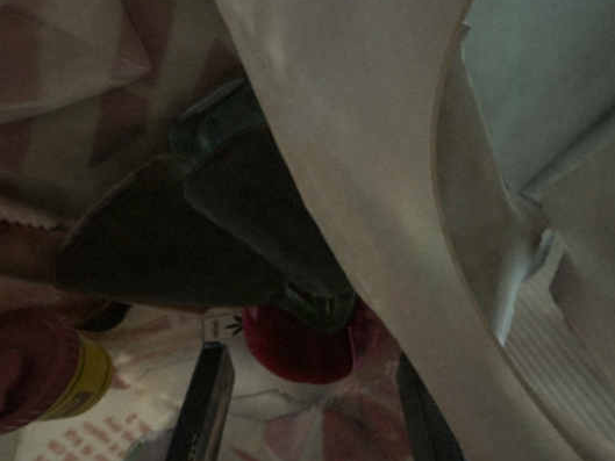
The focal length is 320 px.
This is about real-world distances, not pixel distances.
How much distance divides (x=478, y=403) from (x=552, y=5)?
0.168 metres

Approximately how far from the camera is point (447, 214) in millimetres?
79

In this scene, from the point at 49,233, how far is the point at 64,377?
0.071 m

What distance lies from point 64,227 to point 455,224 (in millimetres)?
124

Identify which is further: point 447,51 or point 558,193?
point 558,193

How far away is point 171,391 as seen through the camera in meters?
0.246

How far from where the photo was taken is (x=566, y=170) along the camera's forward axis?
8.26 inches

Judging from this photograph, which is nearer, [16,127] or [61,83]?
[61,83]

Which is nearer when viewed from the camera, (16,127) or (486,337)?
(486,337)

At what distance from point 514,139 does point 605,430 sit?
18.5 centimetres

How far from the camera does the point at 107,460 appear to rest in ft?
0.689

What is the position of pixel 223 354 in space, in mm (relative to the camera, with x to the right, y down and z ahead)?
(-26, 40, 105)

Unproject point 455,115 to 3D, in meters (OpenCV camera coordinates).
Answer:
(0.033, -0.026, 0.071)

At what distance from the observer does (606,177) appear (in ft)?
0.295

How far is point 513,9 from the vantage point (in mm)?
119

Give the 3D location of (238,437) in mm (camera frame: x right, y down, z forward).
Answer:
(-42, 129, 206)

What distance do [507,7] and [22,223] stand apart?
0.181m

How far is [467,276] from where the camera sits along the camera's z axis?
86mm

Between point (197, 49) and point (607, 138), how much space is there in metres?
0.237

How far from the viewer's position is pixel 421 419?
0.089m

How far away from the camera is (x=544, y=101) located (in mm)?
165

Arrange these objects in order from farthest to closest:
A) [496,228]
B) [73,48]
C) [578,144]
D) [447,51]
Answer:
[578,144], [496,228], [73,48], [447,51]

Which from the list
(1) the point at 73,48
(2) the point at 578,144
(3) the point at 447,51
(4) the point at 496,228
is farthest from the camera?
(2) the point at 578,144
